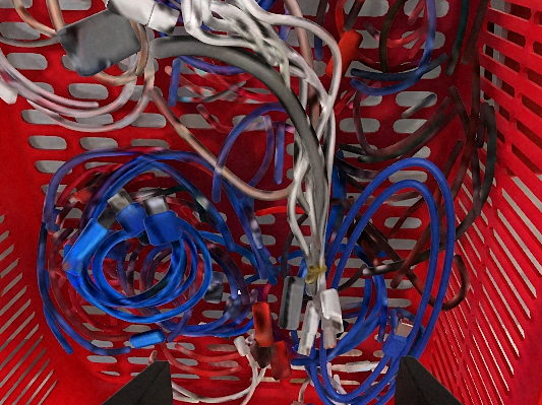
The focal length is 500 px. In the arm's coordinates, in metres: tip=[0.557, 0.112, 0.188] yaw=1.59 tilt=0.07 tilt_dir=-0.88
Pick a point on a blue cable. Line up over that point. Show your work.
Blue cable: at (135, 220)
Going straight down, the gripper lands at: (313, 167)
Offset right in the image: about -0.075 m
Offset up in the image: about -0.025 m
Image right, in the arm's axes = (cos(yaw), sin(yaw)) = (cos(1.59), sin(1.59)) = (-0.019, 1.000)
Image up, in the arm's axes = (-sin(yaw), cos(yaw)) = (-1.000, -0.019)
Move = offset right * image right + offset up * image up = -0.075 * (-0.019, 1.000) + (-0.025) * (-1.000, -0.019) = (0.026, -0.075) m
Target = tip + move = (0.557, 0.112) + (0.026, -0.075) = (0.583, 0.037) m
Distance to move = sqrt(0.026^2 + (-0.075)^2) = 0.079 m
Lined up already (within 0.02 m)? 0.079 >= 0.02, so no
